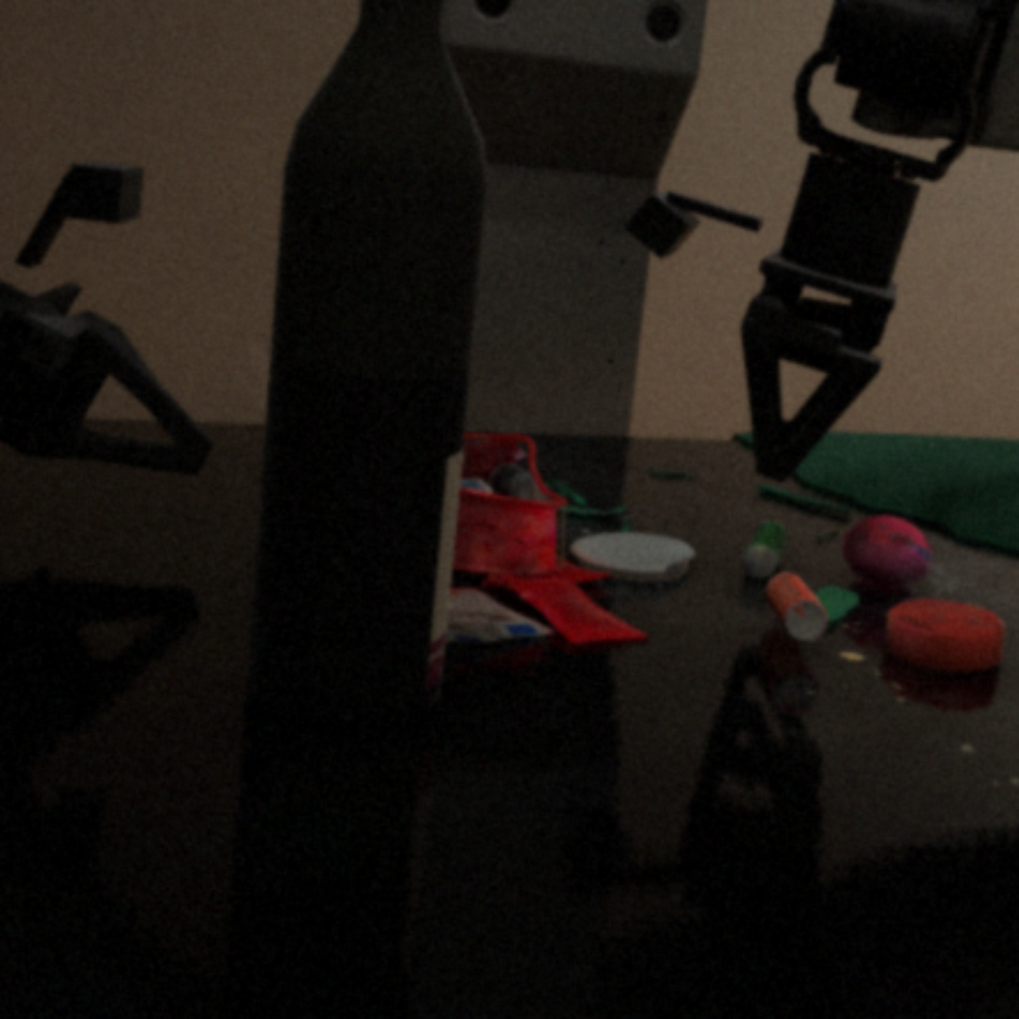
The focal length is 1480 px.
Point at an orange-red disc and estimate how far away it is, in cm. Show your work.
Location: (953, 637)
Edge pixels: (885, 636), (1002, 636)
Size in the image = 1002 − 885 = 117 px
Actual size ≈ 5.1 cm
Distance from the camera = focal length × actual size / size in the image = 1480 × 5.1 / 117 = 64.5 cm
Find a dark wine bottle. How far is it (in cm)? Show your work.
Location: (353, 287)
Edge pixels: (272, 334), (472, 351)
Size in the image = √((472 − 272)² + (351 − 334)²) = 201 px
Actual size ≈ 6.7 cm
Distance from the camera = focal length × actual size / size in the image = 1480 × 6.7 / 201 = 49.3 cm
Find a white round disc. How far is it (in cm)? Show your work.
Location: (616, 552)
Edge pixels: (576, 556), (693, 556)
Size in the image = 693 − 576 = 117 px
Actual size ≈ 6.0 cm
Distance from the camera = focal length × actual size / size in the image = 1480 × 6.0 / 117 = 75.9 cm
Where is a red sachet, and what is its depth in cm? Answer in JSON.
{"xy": [552, 593], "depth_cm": 66.4}
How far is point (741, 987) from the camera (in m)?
0.388
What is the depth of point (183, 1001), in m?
0.355
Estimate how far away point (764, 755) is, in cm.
53.6
